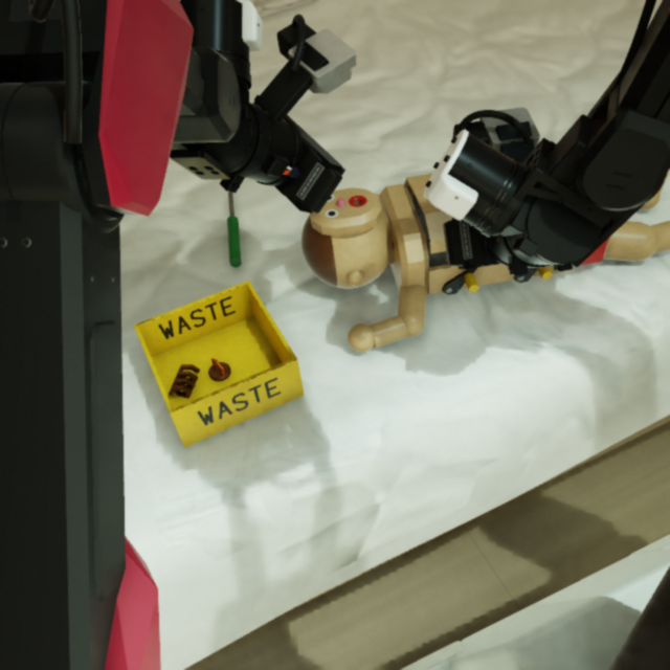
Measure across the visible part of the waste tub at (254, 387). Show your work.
Real size ≈ 13.5 cm
Edge pixels: (159, 386), (281, 334)
Size in the image = √((281 − 159)² + (386 − 334)²) = 133 px
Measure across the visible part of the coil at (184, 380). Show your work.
Real size ≈ 3.4 cm
Edge pixels: (178, 395), (192, 365)
Size in the image = √((192 − 178)² + (395 − 365)²) = 33 px
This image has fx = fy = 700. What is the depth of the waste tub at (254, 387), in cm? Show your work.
Depth = focal length × real size / size in the image = 700 × 13.5 / 133 = 71.1 cm
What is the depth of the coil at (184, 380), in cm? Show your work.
Depth = focal length × real size / size in the image = 700 × 3.4 / 33 = 72.1 cm
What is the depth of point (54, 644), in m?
0.287
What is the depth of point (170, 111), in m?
0.328
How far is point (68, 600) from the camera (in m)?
0.285
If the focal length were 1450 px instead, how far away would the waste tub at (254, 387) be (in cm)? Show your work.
Depth = focal length × real size / size in the image = 1450 × 13.5 / 133 = 147.2 cm
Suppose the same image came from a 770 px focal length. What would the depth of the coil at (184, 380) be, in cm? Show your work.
Depth = focal length × real size / size in the image = 770 × 3.4 / 33 = 79.3 cm
